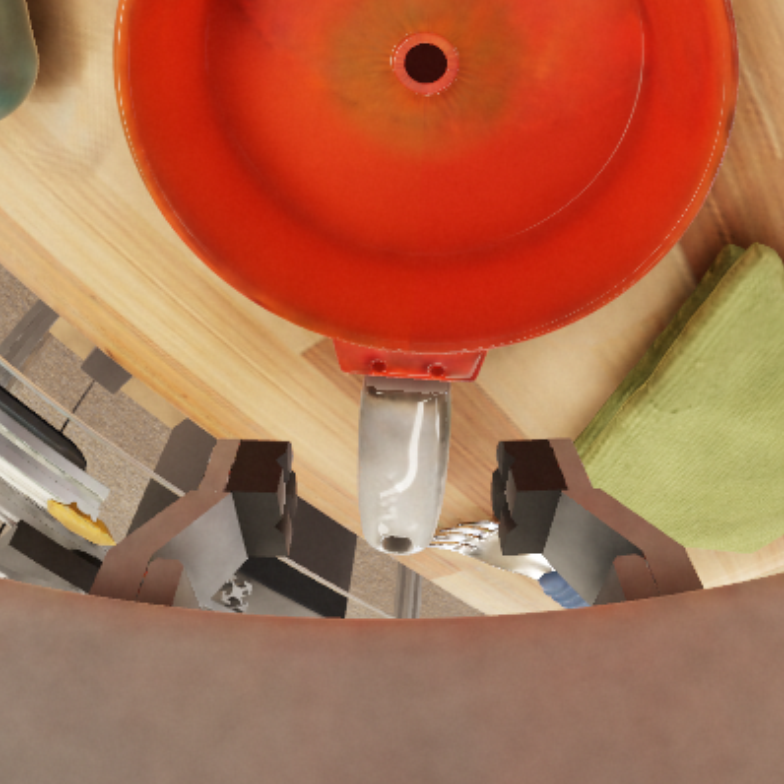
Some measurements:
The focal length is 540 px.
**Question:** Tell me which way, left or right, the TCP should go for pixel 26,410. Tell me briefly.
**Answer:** I'd say left.

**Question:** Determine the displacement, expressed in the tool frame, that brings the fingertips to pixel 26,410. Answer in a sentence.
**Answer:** Move 154 mm to the left, 44 mm down and 76 mm forward.

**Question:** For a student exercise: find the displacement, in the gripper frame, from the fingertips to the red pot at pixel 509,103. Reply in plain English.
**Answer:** 20 mm to the right, 69 mm up and 12 mm forward, relative to the hand.

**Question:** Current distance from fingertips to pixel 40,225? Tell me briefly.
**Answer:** 104 mm in a straight line.

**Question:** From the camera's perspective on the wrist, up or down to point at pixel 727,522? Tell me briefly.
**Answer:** Go down to aim at pixel 727,522.

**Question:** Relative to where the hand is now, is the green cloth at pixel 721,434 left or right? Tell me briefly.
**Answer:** It's right for the green cloth.

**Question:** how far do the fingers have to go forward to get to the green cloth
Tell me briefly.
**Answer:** It's 8 mm.

